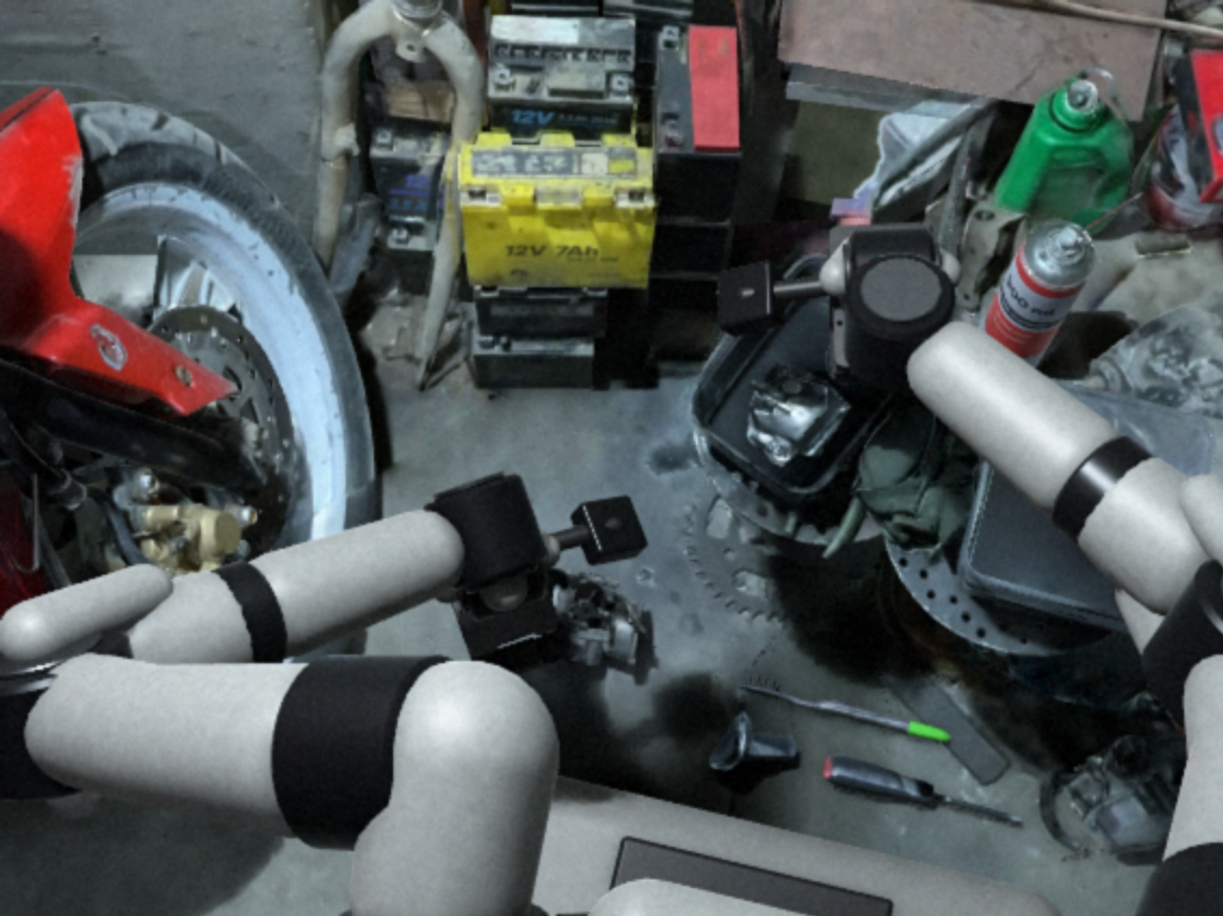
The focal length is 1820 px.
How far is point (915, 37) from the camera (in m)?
1.59
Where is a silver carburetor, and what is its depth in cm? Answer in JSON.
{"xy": [807, 411], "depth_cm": 131.7}
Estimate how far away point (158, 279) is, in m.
1.36
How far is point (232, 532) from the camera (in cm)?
126.6
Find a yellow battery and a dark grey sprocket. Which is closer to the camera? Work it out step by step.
Yellow battery: at (601, 240), depth: about 142.6 cm
Dark grey sprocket: at (794, 560), depth: about 159.5 cm
Compare the depths: 142.6 < 159.5
Answer: yellow battery
